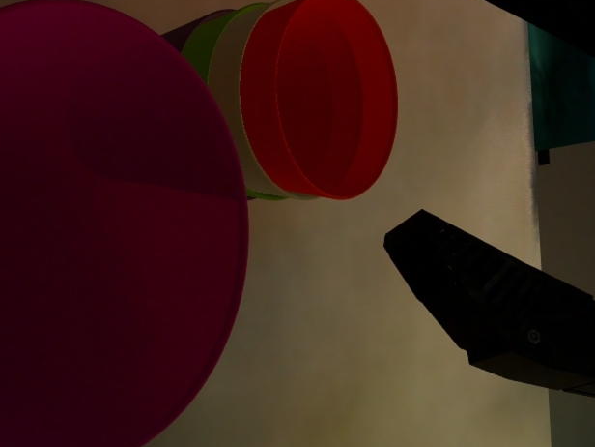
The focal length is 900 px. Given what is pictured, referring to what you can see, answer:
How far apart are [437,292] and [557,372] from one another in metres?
0.044

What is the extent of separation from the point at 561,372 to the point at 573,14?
5.45 inches

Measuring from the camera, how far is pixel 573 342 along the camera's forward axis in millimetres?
281

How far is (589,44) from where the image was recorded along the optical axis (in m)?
0.348

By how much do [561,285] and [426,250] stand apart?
0.152ft

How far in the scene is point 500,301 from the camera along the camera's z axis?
0.278m

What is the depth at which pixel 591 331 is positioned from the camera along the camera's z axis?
11.21 inches

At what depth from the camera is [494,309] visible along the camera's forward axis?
0.275 m

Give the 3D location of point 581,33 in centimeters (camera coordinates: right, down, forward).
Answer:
(10.8, -7.2, 34.4)

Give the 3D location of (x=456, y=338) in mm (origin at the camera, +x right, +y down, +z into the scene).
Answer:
(52, 37, 294)

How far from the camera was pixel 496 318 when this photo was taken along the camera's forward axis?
0.274m

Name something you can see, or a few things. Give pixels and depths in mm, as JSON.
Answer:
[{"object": "pink plastic cup", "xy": [109, 190], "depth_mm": 202}]

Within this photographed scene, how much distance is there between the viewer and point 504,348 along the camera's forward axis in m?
0.275

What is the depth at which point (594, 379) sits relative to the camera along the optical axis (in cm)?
28.2

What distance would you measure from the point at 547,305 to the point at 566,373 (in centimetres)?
2.2
